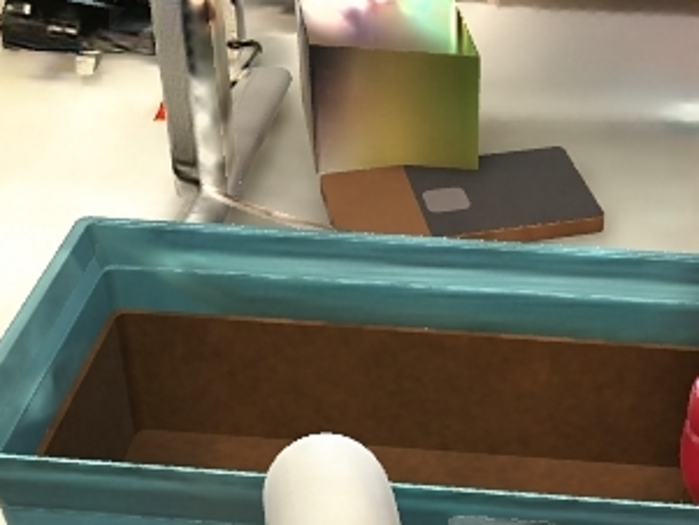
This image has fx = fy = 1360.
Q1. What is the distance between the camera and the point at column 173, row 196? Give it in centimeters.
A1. 183.6

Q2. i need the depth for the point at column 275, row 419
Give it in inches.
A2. 15.4

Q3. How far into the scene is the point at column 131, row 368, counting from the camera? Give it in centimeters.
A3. 39.0

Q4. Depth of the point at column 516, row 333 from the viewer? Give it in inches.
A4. 14.5

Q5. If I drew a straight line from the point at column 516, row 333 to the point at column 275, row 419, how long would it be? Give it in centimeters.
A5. 7.5

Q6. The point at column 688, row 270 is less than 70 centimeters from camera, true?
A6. Yes.

